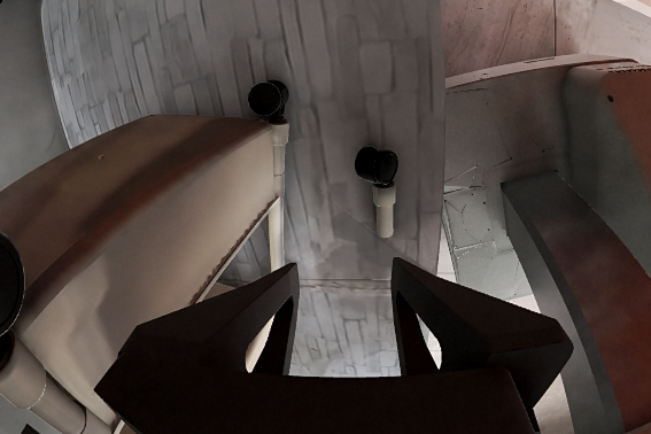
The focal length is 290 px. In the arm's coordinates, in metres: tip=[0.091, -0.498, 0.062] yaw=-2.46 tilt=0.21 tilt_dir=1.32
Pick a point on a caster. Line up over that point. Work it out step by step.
Caster: at (380, 172)
Spot straight below the gripper: (374, 164)
Offset right in the picture ~ 0.006 m
Offset up in the picture ~ -0.006 m
Picture right, in the arm's axes = (cos(yaw), sin(yaw)) = (cos(-2.46), sin(-2.46)) = (-0.777, -0.630)
Picture up, in the arm's axes = (-sin(yaw), cos(yaw)) = (0.630, -0.777)
Move = offset right * picture right + offset up * picture up = 0.006 * (-0.777, -0.630) + (-0.006) * (0.630, -0.777) = (-0.008, 0.001) m
Goal = tip + move = (0.091, -0.498) + (-0.008, 0.001) = (0.083, -0.497) m
Length of the move = sqrt((-0.008)**2 + 0.001**2) = 0.008 m
Lined up before moving (within 0.02 m)? 0.008 < 0.02, so yes
